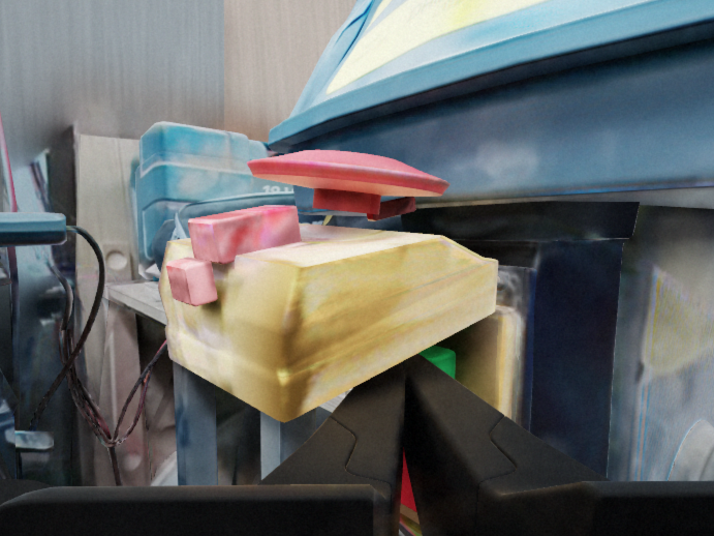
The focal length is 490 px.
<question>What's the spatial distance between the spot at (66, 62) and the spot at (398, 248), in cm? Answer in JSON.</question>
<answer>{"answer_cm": 98.8}</answer>
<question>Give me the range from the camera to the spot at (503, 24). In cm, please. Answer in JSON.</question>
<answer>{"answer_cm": 10.8}</answer>
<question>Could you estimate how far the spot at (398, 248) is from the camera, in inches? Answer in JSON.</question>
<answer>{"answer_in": 3.2}</answer>
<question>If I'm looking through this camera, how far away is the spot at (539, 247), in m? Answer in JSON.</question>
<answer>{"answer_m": 0.114}</answer>
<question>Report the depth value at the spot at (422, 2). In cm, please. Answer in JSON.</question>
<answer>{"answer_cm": 13.5}</answer>
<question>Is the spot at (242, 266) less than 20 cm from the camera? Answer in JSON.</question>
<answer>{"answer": true}</answer>
